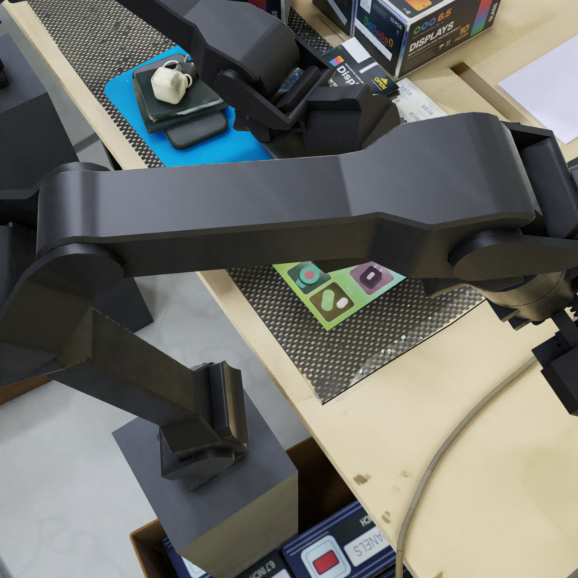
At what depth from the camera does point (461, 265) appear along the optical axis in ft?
0.999

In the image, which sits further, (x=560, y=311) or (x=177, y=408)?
(x=177, y=408)

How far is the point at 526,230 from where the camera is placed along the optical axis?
1.011ft

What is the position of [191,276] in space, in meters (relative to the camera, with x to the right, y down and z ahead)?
(-0.244, -0.031, 1.633)

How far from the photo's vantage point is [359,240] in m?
0.307

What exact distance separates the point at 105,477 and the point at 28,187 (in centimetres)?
68.4

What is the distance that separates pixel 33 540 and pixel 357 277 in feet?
3.274

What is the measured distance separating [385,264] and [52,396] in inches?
52.60

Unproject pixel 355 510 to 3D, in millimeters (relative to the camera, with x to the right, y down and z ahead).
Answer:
(111, 368, 1088)

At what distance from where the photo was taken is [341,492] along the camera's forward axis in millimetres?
1382

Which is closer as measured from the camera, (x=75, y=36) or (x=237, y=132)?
(x=237, y=132)

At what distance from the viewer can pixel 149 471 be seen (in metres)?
0.663

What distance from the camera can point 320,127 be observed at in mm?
541

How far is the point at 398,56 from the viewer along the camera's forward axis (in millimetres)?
867

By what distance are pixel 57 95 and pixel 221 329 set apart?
2.994 feet

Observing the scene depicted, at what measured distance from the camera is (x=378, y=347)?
0.720 metres

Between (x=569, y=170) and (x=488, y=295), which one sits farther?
(x=488, y=295)
